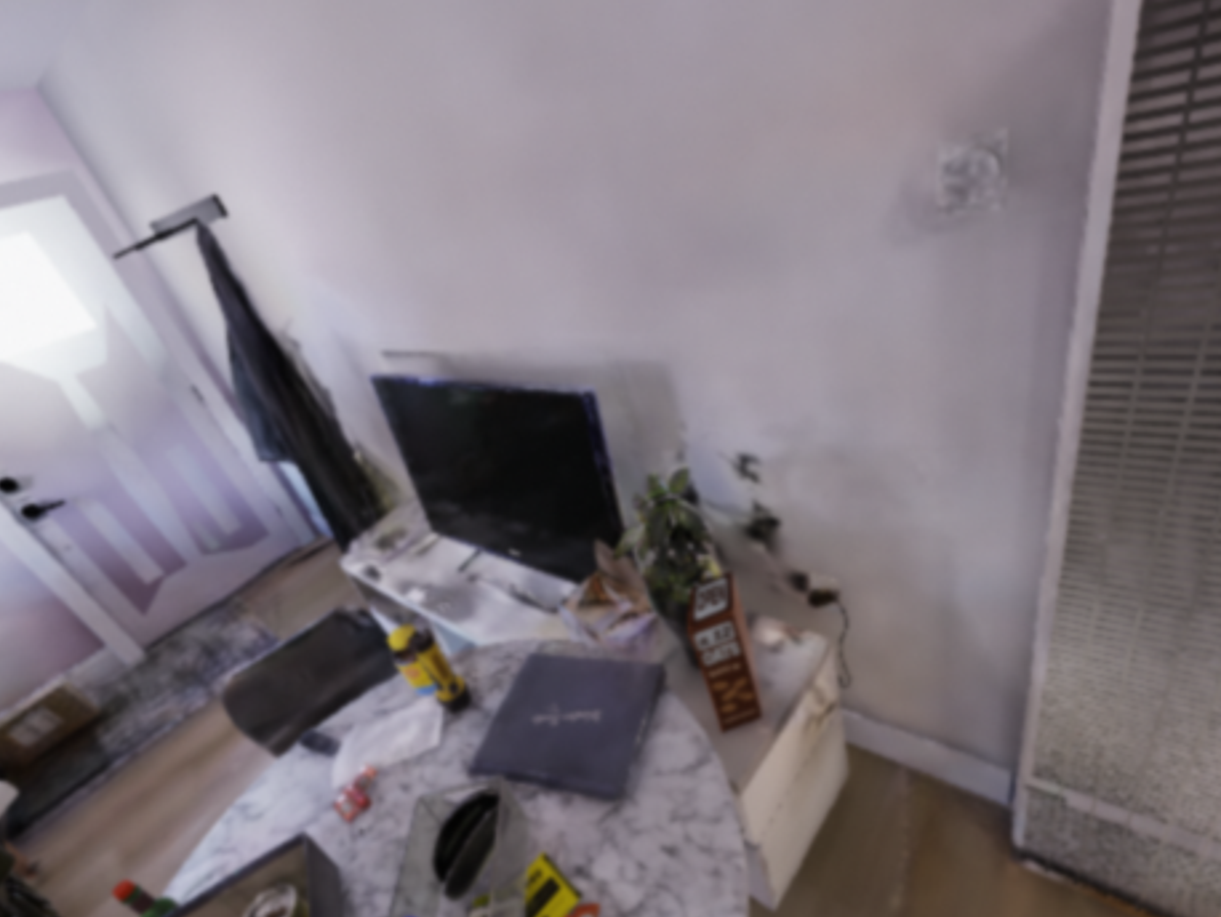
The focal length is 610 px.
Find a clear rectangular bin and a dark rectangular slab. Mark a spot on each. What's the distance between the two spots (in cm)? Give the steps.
Clear rectangular bin: at (422, 886), depth ~ 92.4 cm
Dark rectangular slab: at (561, 750), depth ~ 111.3 cm
Offset in the image plane ~ 22.7 cm
Depth offset = 111.3 - 92.4 = 18.9 cm
Total distance = sqrt(offset in the image plane**2 + depth offset**2) = sqrt(22.7**2 + 18.9**2) = 29.5 cm
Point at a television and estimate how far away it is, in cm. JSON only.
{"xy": [478, 454], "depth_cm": 169.0}
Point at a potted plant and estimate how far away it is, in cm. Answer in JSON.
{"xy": [673, 579], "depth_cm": 119.9}
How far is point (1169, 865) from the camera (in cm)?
117.4
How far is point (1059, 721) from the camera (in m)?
1.16
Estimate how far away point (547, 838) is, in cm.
100.0
